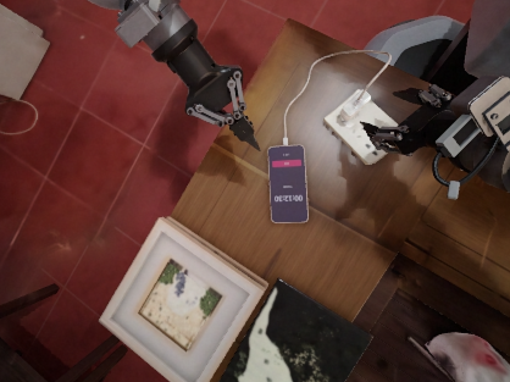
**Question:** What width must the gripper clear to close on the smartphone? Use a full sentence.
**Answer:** From the image, the width of the smartphone is estimated at 73 millimetres.

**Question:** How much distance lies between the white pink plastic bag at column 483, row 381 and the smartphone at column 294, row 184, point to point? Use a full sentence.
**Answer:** The real-world distance between the white pink plastic bag at column 483, row 381 and the smartphone at column 294, row 184 is approximately 460 millimetres.

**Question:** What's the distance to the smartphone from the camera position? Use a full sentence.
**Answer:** From the look of it, the smartphone is 671 millimetres from the camera.

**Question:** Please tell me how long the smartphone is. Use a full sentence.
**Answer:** The physical length of the smartphone comes to roughly 160 millimetres.

